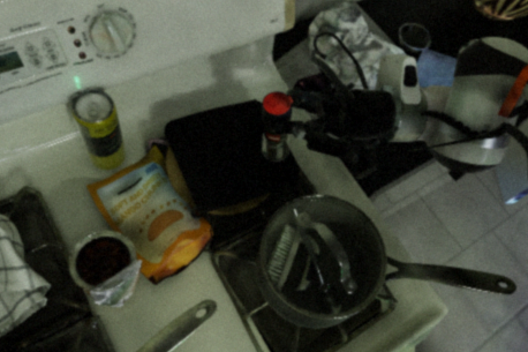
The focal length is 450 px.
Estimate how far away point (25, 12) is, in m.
0.515
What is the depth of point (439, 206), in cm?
188.3
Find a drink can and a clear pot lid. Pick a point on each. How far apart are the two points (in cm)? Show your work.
Drink can: pixel (111, 148), depth: about 66.6 cm
Clear pot lid: pixel (348, 270), depth: about 55.4 cm
Gap in the image plane: about 37.6 cm
Depth gap = 66.6 - 55.4 = 11.2 cm
Straight-line distance = sqrt(gap in the image plane^2 + depth gap^2) = sqrt(37.6^2 + 11.2^2) = 39.2 cm
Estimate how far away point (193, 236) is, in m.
0.630
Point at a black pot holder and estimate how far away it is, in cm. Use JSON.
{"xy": [216, 164], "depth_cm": 69.8}
